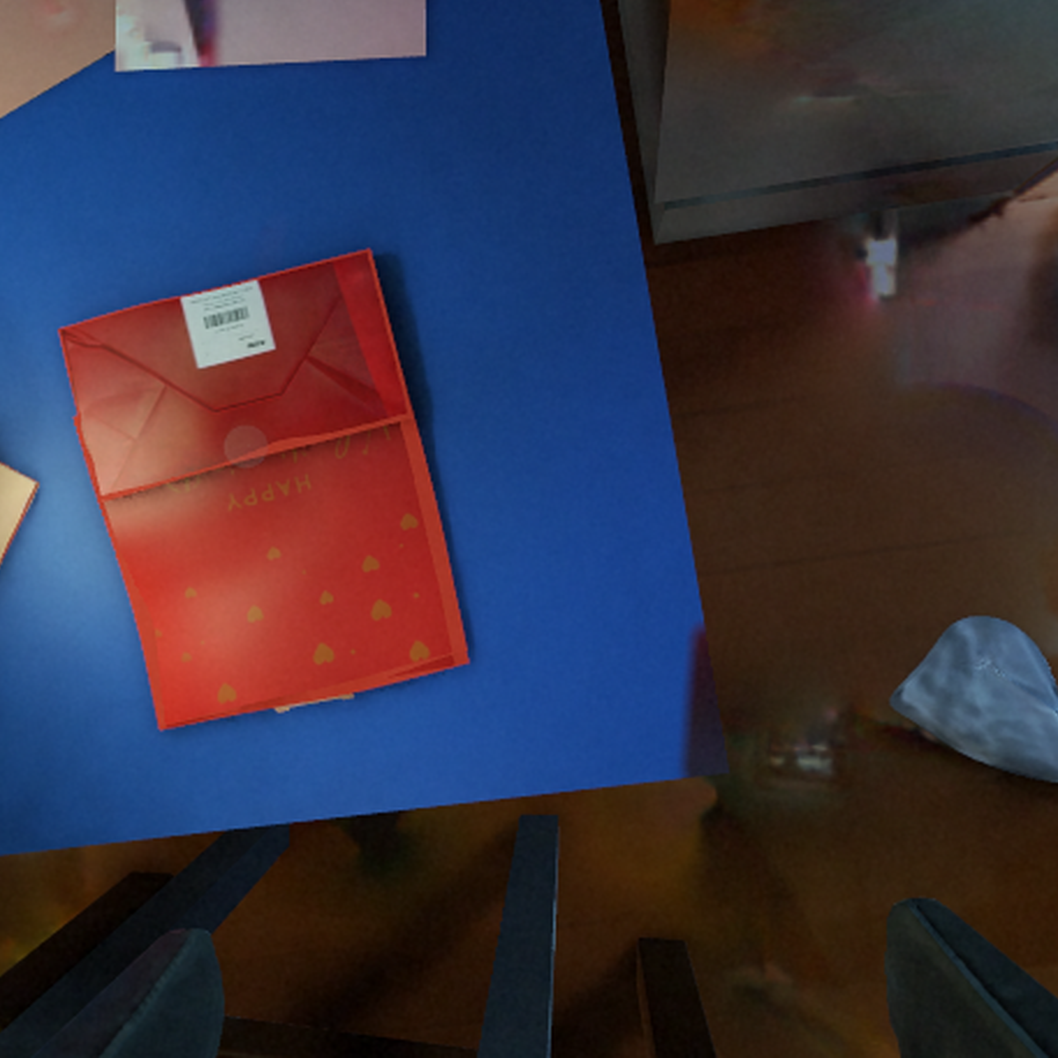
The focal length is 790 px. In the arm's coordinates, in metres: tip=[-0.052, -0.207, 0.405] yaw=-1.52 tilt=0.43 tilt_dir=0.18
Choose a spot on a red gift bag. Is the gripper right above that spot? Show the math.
Red gift bag: pixel (193, 535)
Spot straight below the gripper: (567, 613)
Offset right in the picture: about -0.208 m
Offset up in the picture: about 0.048 m
Picture right, in the arm's axes = (cos(yaw), sin(yaw)) = (cos(-1.52), sin(-1.52)) = (0.051, -0.999)
Picture up, in the arm's axes = (-sin(yaw), cos(yaw)) = (0.999, 0.051)
Move = offset right * picture right + offset up * picture up = -0.208 * (0.051, -0.999) + 0.048 * (0.999, 0.051) = (0.037, 0.210) m
Goal = tip + move = (-0.052, -0.207) + (0.037, 0.210) = (-0.015, 0.003) m
Distance to move = sqrt(0.037^2 + 0.210^2) = 0.213 m
Lined up (within 0.02 m)? 0.213 >= 0.02, so no
